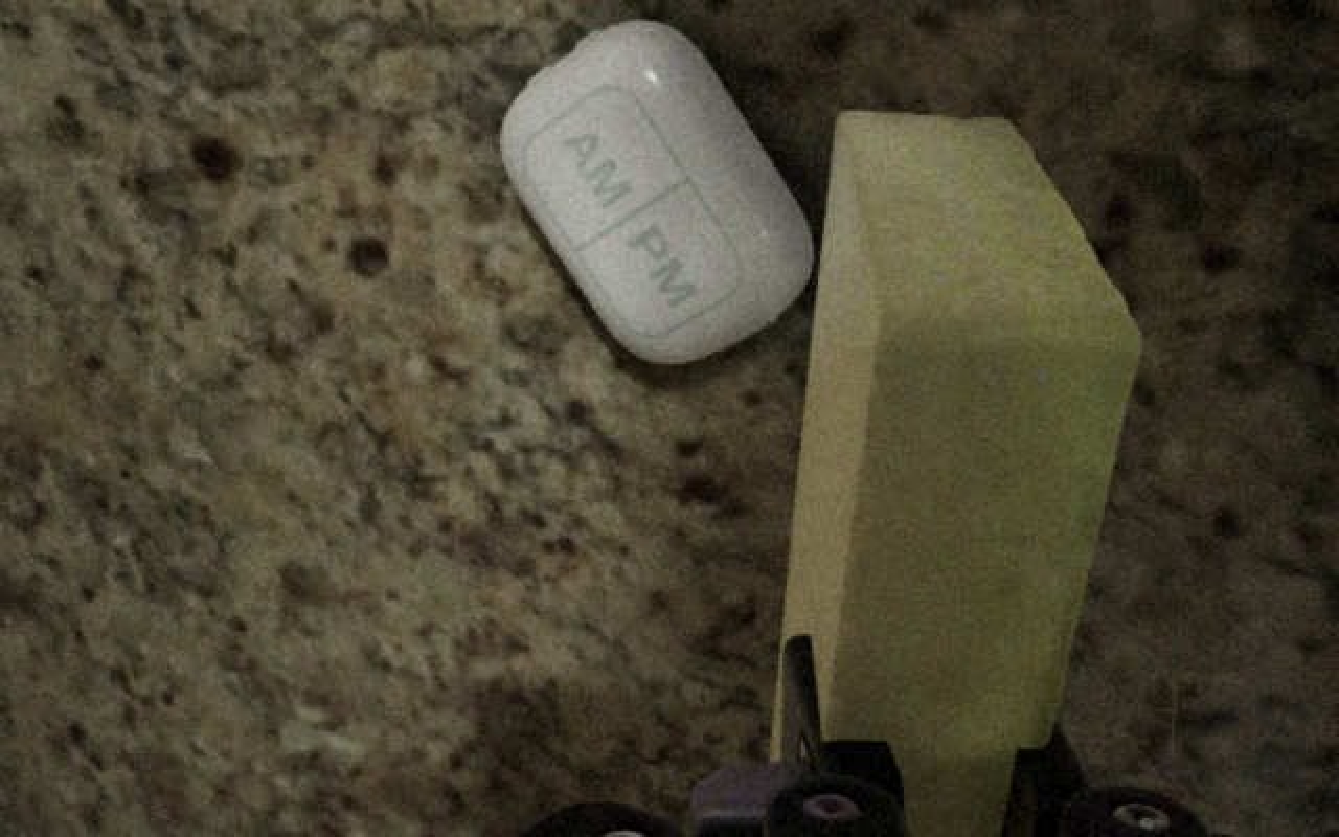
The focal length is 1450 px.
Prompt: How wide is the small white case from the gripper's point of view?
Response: around 4.2 cm

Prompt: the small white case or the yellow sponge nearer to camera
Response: the yellow sponge

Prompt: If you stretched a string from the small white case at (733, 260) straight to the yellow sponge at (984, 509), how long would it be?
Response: around 13.2 cm

